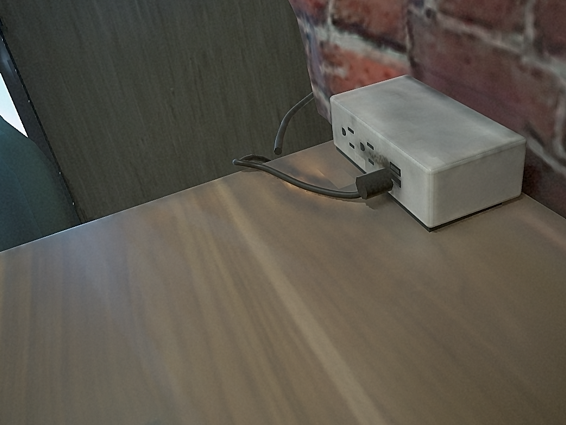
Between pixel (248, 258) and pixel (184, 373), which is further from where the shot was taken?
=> pixel (248, 258)
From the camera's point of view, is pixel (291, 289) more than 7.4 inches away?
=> yes
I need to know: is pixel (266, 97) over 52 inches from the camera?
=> yes
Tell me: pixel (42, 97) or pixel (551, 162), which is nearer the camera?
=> pixel (551, 162)
